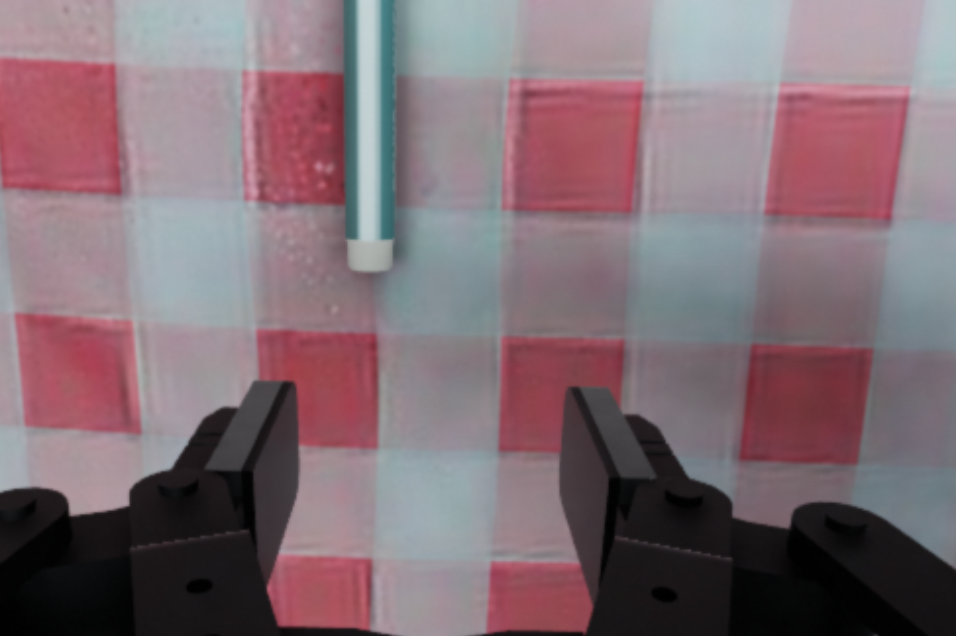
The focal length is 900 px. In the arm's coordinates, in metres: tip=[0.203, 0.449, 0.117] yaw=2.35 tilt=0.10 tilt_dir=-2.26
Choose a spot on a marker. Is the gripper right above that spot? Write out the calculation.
Marker: pixel (379, 42)
Where the gripper would land: (434, 298)
Gap right in the image ≈ -0.017 m
Gap up in the image ≈ 0.078 m
Image right, in the arm's axes = (cos(yaw), sin(yaw)) = (cos(2.35), sin(2.35)) = (-0.703, 0.711)
Image up, in the arm's axes = (-sin(yaw), cos(yaw)) = (-0.711, -0.703)
Move = gap right × image right + gap up × image up = -0.017 × (-0.703, 0.711) + 0.078 × (-0.711, -0.703) = (-0.044, -0.067) m
Target = tip + move = (0.203, 0.449) + (-0.044, -0.067) = (0.159, 0.382) m
Length of the move = √((-0.044)² + (-0.067)²) = 0.080 m
Lined up (within 0.02 m)? 0.080 ≥ 0.02, so no
